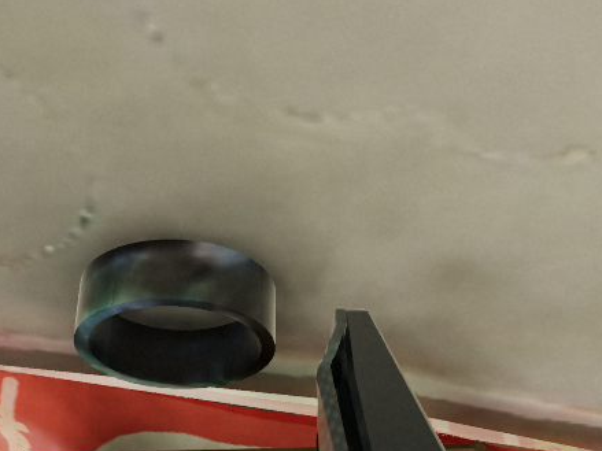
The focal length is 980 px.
Q: Would you say the surface at (114, 400) or the surface at (372, 374) is farther from the camera?
A: the surface at (114, 400)
Q: Less than 7.8 centimetres between the lens and the surface at (207, 331)?
A: nope
Q: Find the distance between the small black ring at (167, 362) and the camera. [cm]
A: 11.4 centimetres
Q: From the camera, how far is the surface at (146, 299) in cm?
A: 9.6 centimetres
Q: Say the depth of the surface at (29, 381). [cm]
A: 11.6 centimetres
Q: how far apart the small black ring at (167, 362) and the surface at (372, 374)
[cm]
A: 3.6 centimetres
